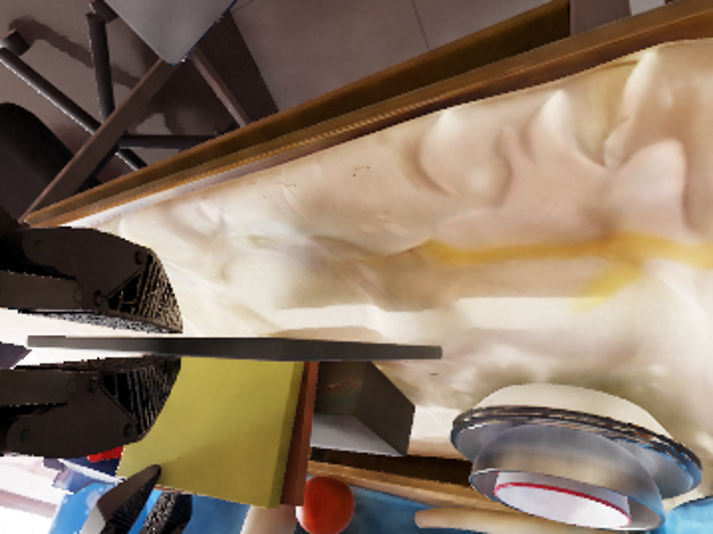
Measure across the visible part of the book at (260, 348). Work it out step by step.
Real size ≈ 23.1 cm
Edges: (26, 345), (442, 351)
Size in the image = √((442 - 26)² + (351 - 345)²) = 416 px
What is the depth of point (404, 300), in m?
0.26
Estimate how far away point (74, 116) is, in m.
1.06
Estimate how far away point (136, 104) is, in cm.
68.8
